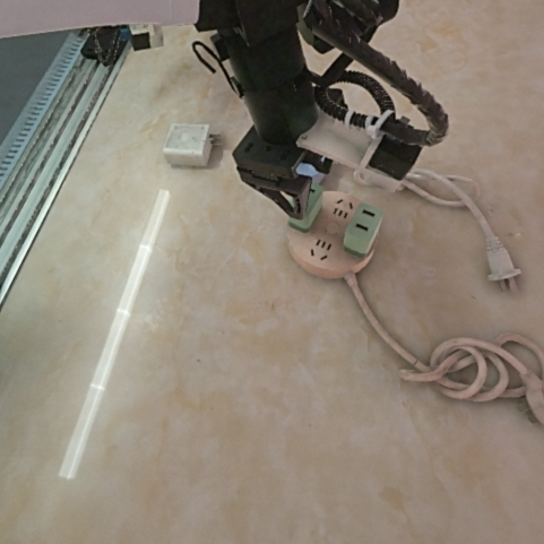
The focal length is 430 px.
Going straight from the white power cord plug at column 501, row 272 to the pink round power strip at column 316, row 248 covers 0.19 m.
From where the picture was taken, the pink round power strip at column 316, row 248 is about 0.49 m away.
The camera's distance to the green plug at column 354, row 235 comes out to 0.44 m.
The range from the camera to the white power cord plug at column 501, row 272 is 0.48 m.
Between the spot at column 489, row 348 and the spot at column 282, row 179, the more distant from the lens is the spot at column 489, row 348.
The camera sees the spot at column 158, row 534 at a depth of 0.42 m.
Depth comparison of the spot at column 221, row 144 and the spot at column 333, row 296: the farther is the spot at column 221, row 144.
